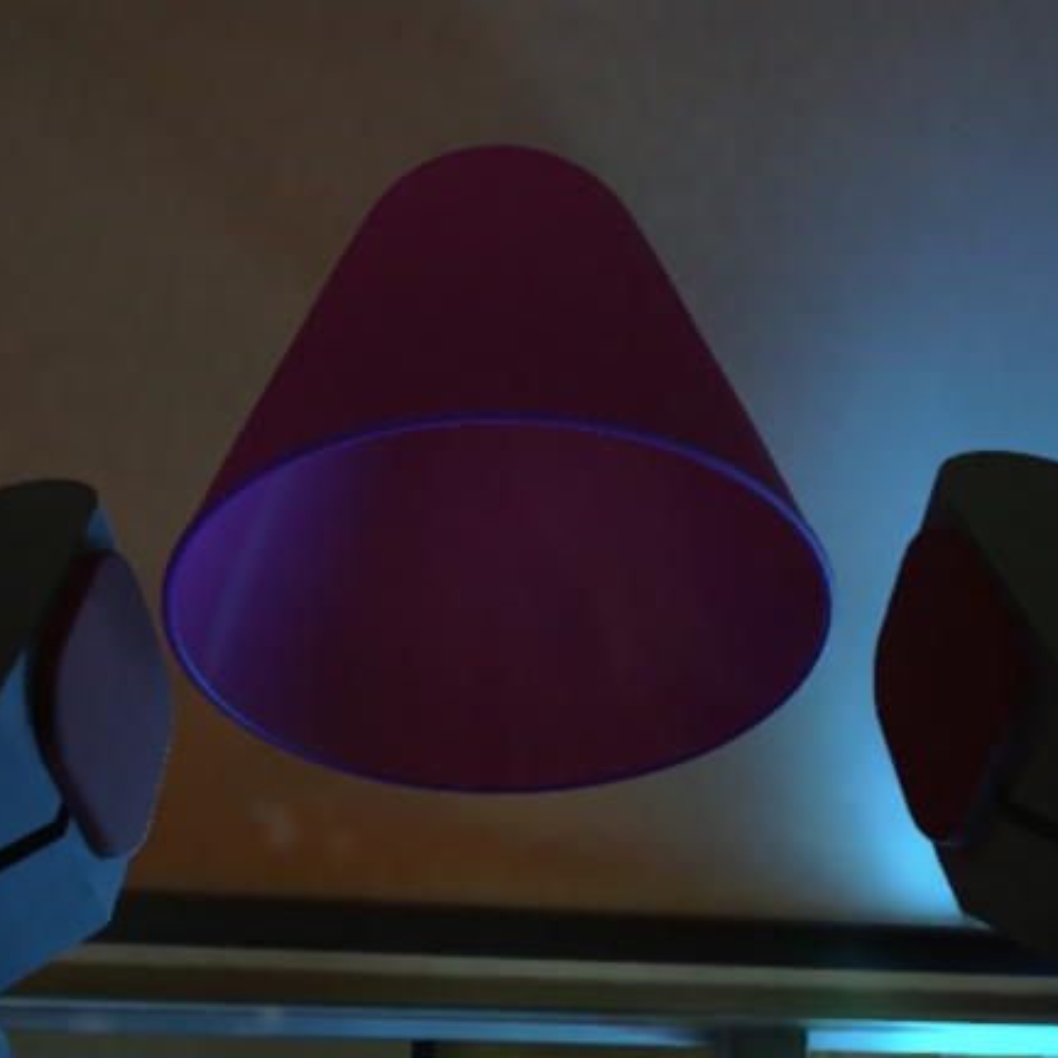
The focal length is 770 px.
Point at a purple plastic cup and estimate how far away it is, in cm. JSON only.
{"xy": [508, 579], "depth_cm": 14.5}
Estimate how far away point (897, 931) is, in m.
0.485
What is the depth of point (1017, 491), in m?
0.092
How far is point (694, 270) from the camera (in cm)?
14.9
